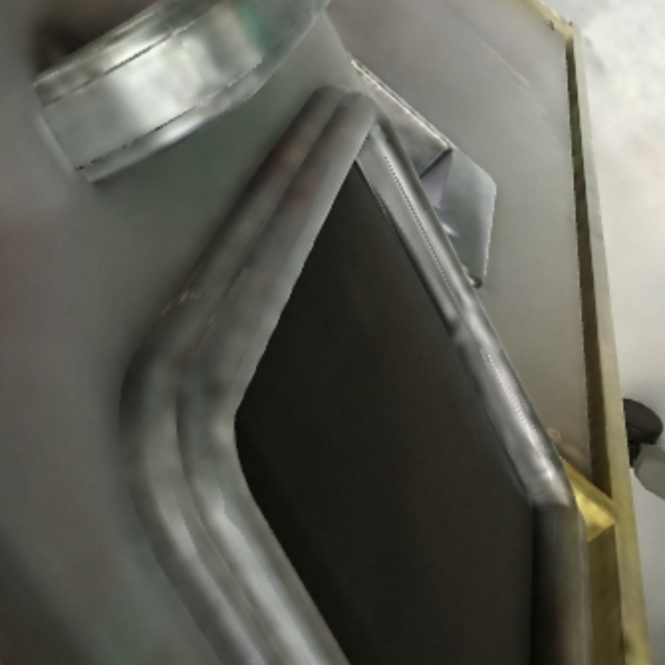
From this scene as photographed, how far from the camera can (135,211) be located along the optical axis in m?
0.182

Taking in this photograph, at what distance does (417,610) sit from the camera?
0.230 metres

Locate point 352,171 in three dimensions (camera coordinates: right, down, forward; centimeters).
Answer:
(0.5, -4.1, 29.1)

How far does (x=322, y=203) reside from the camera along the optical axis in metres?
0.228

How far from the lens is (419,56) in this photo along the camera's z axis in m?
0.641

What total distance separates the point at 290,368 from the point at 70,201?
0.063 meters

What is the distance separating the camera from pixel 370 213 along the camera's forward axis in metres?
0.292

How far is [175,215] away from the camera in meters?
0.194

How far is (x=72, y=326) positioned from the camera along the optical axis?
15.5 centimetres

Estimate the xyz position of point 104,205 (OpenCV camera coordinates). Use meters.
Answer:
(-0.035, -0.019, 0.173)

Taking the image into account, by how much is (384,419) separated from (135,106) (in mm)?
108

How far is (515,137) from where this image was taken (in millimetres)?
659

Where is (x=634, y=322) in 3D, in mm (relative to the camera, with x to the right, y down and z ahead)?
(303, -11, 1176)

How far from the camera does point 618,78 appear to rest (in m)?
1.064

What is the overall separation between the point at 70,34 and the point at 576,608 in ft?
0.629
